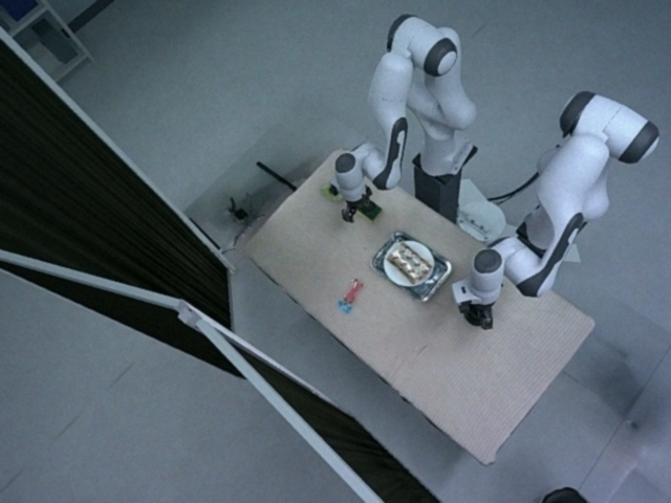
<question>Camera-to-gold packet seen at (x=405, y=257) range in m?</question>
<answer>Its depth is about 1.77 m.</answer>
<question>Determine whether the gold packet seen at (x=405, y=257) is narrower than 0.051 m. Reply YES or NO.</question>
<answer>NO</answer>
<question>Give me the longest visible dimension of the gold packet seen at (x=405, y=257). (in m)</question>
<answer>About 0.15 m.</answer>
